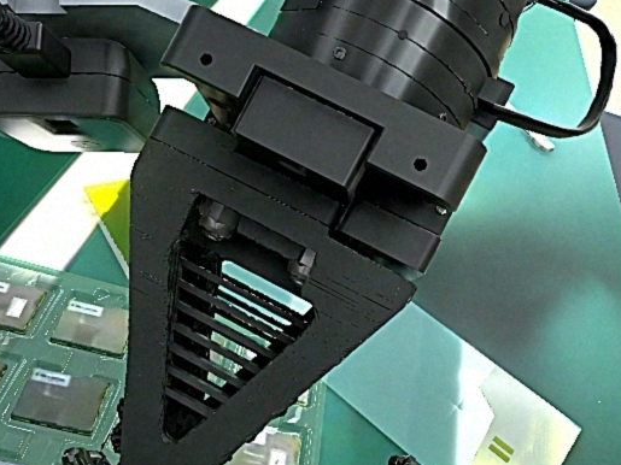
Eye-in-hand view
Seen from the camera, point (x=484, y=383) lies at a depth of 322 millimetres.
The clear plastic strip seen at (x=445, y=424) lies at roughly 298 millimetres from the camera.
In camera coordinates, point (x=145, y=418) has a depth of 150 millimetres.
The camera is separated from point (x=22, y=147) by 366 millimetres.
From where the picture was taken, point (x=596, y=112) is about 187 millimetres away.
